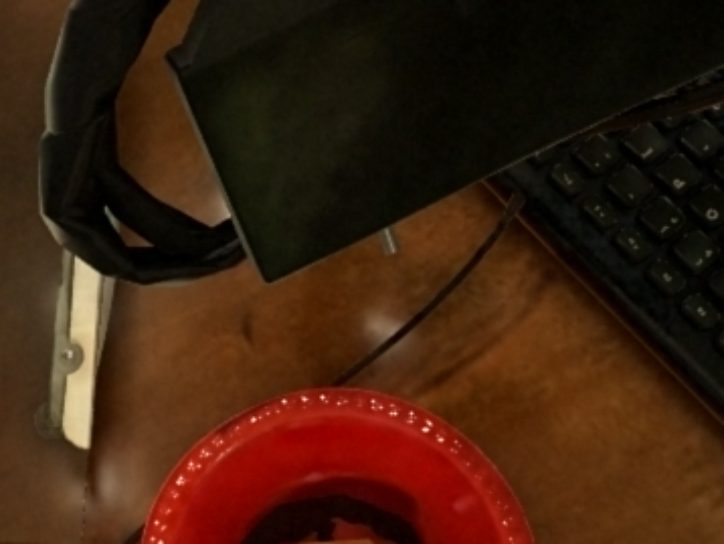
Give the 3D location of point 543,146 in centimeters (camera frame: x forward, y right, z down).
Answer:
(16.8, 2.8, -1.9)

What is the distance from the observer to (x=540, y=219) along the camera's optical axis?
0.451m

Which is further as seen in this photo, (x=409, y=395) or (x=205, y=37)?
(x=409, y=395)

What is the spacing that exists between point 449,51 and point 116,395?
1.027ft

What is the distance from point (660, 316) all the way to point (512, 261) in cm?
6.4

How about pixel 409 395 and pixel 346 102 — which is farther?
pixel 409 395

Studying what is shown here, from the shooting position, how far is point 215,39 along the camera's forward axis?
14.9cm

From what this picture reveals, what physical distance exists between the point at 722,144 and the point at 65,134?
1.206 ft

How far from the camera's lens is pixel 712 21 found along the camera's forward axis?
170mm

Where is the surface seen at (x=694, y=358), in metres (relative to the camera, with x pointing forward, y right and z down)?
(0.437, 0.132, 0.036)

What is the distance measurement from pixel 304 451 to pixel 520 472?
0.096 m

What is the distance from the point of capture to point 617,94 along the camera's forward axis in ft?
0.554

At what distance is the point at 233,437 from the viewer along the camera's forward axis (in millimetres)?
384

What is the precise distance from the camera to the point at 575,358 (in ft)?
1.494

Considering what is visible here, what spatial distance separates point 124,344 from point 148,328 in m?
0.013

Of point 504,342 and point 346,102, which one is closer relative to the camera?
point 346,102

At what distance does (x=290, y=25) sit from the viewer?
0.151 metres

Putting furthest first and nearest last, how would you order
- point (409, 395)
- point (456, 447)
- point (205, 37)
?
point (409, 395)
point (456, 447)
point (205, 37)

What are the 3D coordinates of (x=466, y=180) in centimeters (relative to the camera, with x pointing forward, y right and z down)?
(16.6, 1.6, -1.4)

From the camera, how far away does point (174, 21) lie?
0.486 m

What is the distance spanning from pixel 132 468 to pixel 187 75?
0.309m

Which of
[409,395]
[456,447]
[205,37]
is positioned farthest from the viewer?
[409,395]

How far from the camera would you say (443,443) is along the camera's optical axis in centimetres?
39.0
